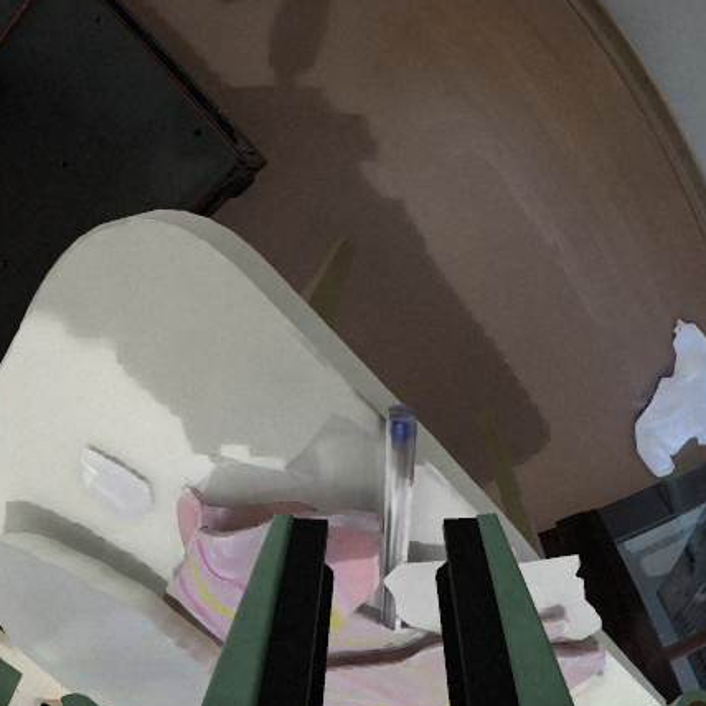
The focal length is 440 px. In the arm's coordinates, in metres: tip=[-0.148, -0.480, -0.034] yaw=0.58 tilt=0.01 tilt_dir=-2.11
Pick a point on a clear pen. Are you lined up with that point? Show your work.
Clear pen: at (400, 525)
Going straight down, the gripper lands at: (384, 449)
Error right in the image: about 0.005 m
Error up in the image: about -0.021 m
Image right, in the arm's axes = (cos(yaw), sin(yaw)) = (cos(0.58), sin(0.58)) = (0.836, 0.548)
Image up, in the arm's axes = (-sin(yaw), cos(yaw)) = (-0.548, 0.836)
Move = error right * image right + error up * image up = 0.005 * (0.836, 0.548) + (-0.021) * (-0.548, 0.836) = (0.016, -0.015) m
Target = tip + move = (-0.148, -0.480) + (0.016, -0.015) = (-0.132, -0.495) m
Distance to move = sqrt(0.016^2 + (-0.015)^2) = 0.022 m
Lined up (within 0.02 m)? 0.022 >= 0.02, so no
